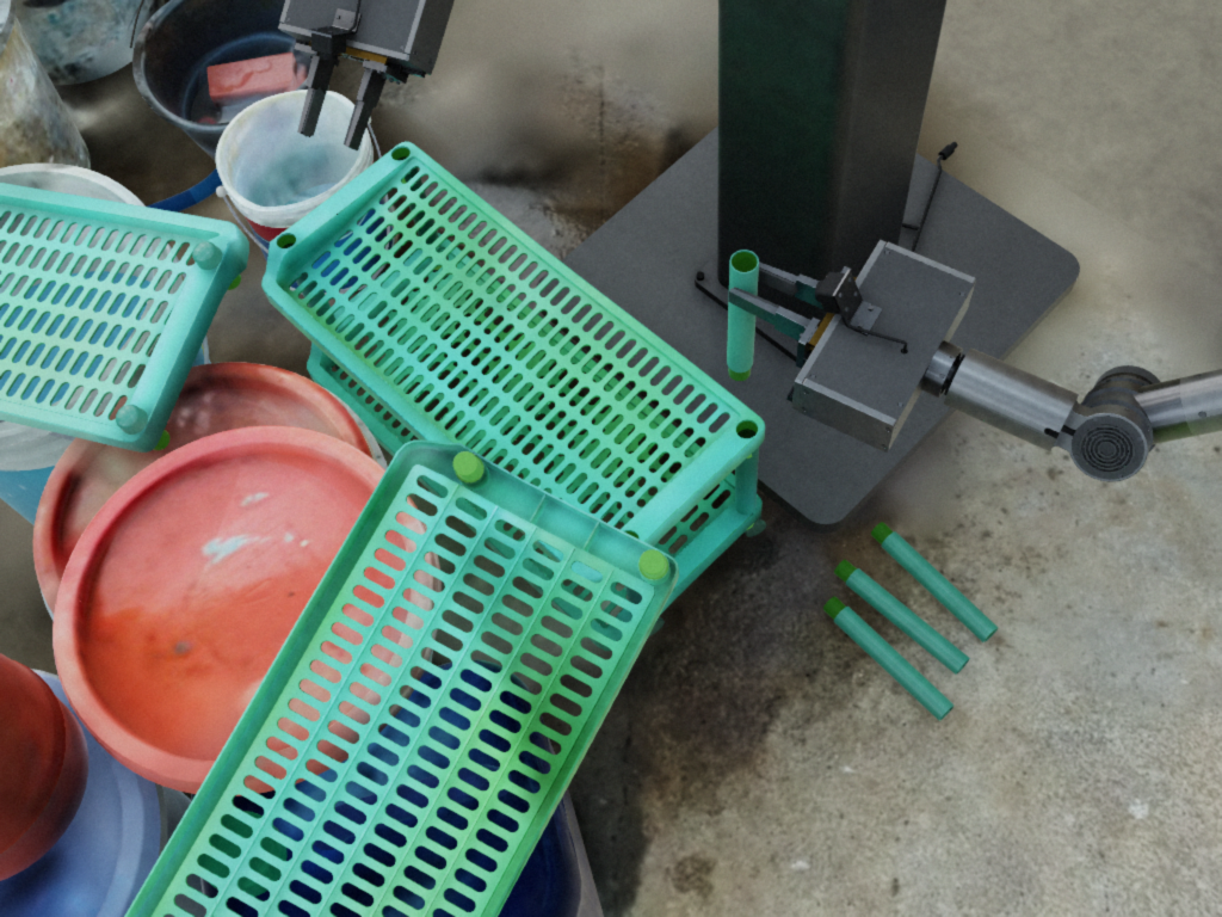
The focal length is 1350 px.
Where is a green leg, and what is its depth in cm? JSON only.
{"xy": [925, 573], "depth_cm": 147.3}
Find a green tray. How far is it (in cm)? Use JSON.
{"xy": [392, 496], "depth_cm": 106.4}
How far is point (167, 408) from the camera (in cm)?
118.2
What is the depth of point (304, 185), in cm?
179.1
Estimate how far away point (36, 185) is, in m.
1.401
